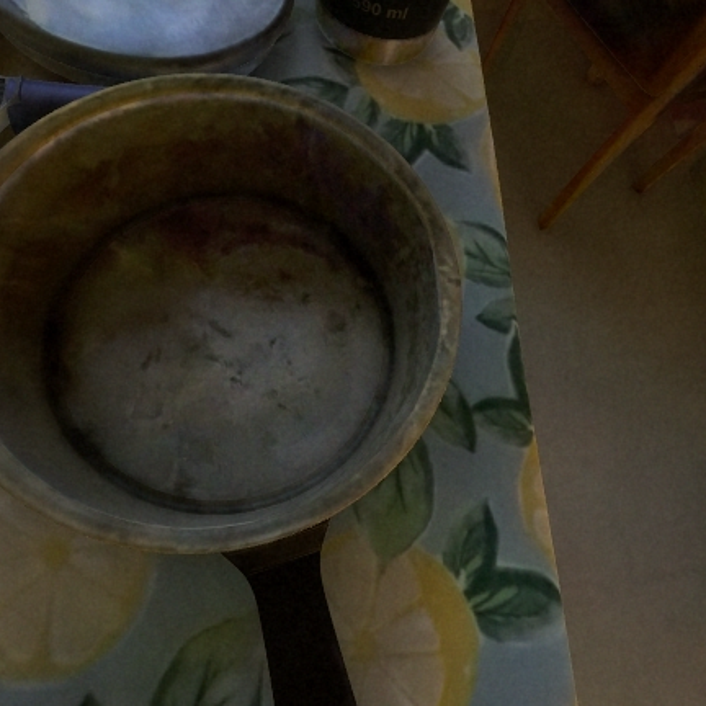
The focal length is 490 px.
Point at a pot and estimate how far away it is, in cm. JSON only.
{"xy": [169, 299], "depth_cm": 21.0}
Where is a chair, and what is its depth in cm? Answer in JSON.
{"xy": [661, 33], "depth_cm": 85.3}
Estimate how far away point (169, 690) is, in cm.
16.7
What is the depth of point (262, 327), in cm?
21.2
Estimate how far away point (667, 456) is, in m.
1.05
